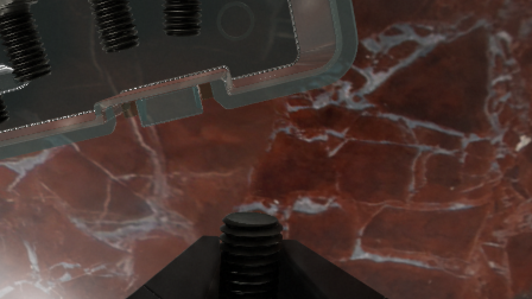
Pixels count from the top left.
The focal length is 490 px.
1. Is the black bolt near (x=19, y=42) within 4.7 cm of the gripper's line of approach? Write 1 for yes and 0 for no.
0
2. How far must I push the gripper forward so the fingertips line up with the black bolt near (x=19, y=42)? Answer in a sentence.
The approach depth from the fingertips to the black bolt near (x=19, y=42) is about 71 mm.
